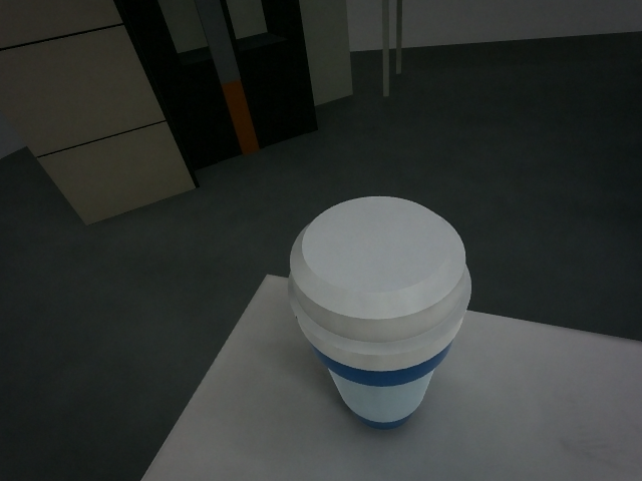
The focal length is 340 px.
Operator: which is deeper point x=104, y=431 or point x=254, y=409
a: point x=104, y=431
b: point x=254, y=409
Robot: a
Operator: How far apart, point to point, are point x=108, y=388 and point x=104, y=431?
a: 144 mm
b: 68 mm
Robot: a
Operator: How much farther away does point x=123, y=319 sit than point x=409, y=260?
a: 571 mm
b: 1211 mm
Robot: b
Operator: Between point x=263, y=270 and point x=640, y=472, which is nearer the lens?
a: point x=263, y=270
b: point x=640, y=472
Robot: b
Operator: Please tell me the depth of point x=108, y=388 as seen from the camera.
a: 2207 mm
b: 1110 mm
c: 558 mm
Robot: b
Operator: Please give distance of point x=409, y=260 from point x=263, y=270.
a: 3702 mm
b: 6136 mm
c: 2233 mm
d: 1347 mm
Robot: d
